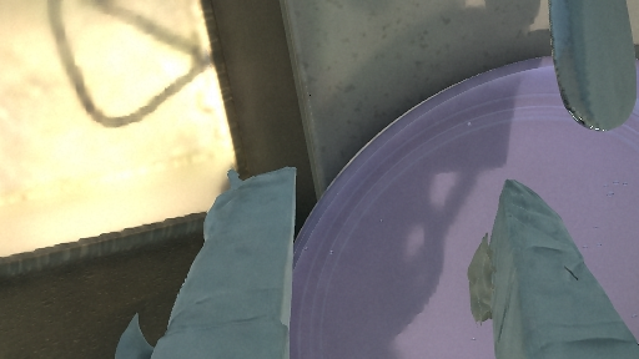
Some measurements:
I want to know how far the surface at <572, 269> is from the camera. 0.104 metres.
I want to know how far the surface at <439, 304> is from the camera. 0.245 metres.
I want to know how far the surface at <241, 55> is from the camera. 0.341 metres.
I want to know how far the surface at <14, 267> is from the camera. 0.421 metres.
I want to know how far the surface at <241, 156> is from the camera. 0.432 metres.
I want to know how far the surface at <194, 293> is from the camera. 0.097 metres.
